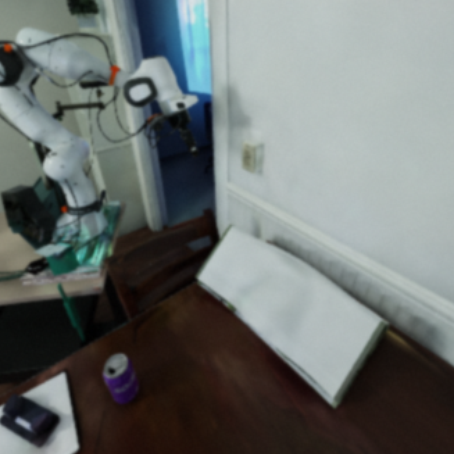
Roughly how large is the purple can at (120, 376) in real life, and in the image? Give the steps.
Actual span ≈ 12.3 cm
Edge pixels: (112, 355), (129, 401)
Apparent span = √((129 − 112)² + (401 − 355)²) = 49 px
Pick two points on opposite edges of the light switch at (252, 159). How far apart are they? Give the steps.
Actual span ≈ 12.7 cm
Edge pixels: (252, 140), (252, 173)
Apparent span = 173 − 140 = 33 px
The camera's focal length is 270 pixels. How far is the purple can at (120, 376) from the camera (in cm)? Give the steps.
Distance from the camera = focal length × actual span ÷ apparent span = 270 × 12.3 ÷ 49 = 67.8 cm
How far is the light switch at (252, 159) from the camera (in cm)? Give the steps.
Distance from the camera = focal length × actual span ÷ apparent span = 270 × 12.7 ÷ 33 = 103.9 cm
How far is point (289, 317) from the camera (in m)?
0.74
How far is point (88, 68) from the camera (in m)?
0.87
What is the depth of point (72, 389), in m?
0.71
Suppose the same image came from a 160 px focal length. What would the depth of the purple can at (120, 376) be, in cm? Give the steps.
Distance from the camera = focal length × actual span ÷ apparent span = 160 × 12.3 ÷ 49 = 40.2 cm
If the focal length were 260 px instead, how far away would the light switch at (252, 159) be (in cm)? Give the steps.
Distance from the camera = focal length × actual span ÷ apparent span = 260 × 12.7 ÷ 33 = 100.1 cm
